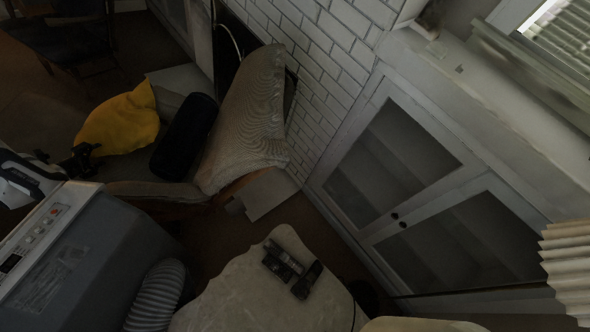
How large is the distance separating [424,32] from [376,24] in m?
0.181

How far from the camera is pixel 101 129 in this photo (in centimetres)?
103.2

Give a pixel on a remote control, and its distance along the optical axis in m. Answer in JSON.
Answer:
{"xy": [296, 264], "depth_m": 0.940}

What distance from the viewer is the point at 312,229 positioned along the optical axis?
65.76 inches

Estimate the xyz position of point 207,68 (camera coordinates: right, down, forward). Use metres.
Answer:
(-0.781, -0.863, 2.099)

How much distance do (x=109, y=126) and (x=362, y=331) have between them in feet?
3.985

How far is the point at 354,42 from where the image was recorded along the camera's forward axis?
941mm

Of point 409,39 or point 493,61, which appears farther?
point 493,61

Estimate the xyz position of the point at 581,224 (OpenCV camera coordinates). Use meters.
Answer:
(0.600, 0.123, 0.494)

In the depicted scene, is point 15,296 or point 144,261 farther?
point 144,261

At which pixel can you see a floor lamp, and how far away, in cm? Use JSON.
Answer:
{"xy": [566, 265], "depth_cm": 45.9}

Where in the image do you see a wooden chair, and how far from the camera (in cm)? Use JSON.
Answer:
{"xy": [81, 40], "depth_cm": 152.0}

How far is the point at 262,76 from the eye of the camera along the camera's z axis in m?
0.874

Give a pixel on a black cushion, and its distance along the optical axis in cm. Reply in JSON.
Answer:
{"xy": [172, 149], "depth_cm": 107.6}

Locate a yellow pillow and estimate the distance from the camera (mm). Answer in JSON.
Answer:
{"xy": [124, 131], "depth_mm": 1019}

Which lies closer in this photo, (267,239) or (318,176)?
(267,239)

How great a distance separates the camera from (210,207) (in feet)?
3.604

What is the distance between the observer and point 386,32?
0.815 metres

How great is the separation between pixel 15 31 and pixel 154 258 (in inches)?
69.03

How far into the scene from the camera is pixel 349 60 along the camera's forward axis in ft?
3.244

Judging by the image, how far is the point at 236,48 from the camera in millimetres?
1262

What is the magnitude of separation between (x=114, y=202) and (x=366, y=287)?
147.6 cm
